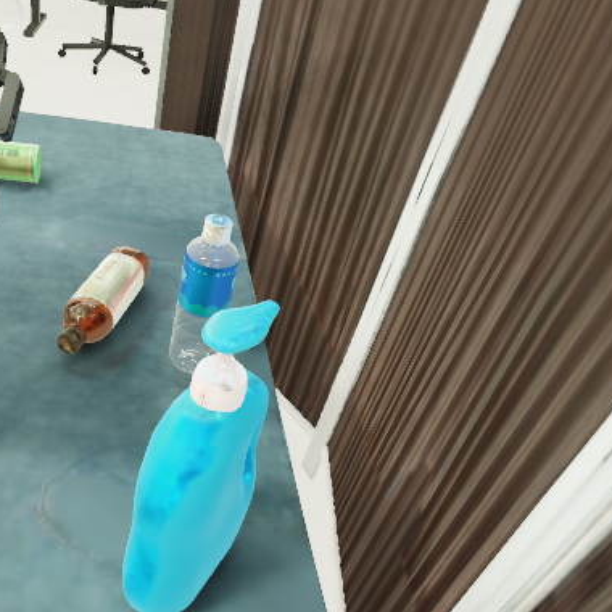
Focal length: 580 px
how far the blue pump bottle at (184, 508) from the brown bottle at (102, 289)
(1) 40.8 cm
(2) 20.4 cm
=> (1) 40.8 cm
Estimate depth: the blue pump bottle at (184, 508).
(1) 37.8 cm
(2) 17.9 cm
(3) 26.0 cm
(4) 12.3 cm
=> (1) 37.8 cm
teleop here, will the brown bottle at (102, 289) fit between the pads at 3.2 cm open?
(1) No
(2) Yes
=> (1) No
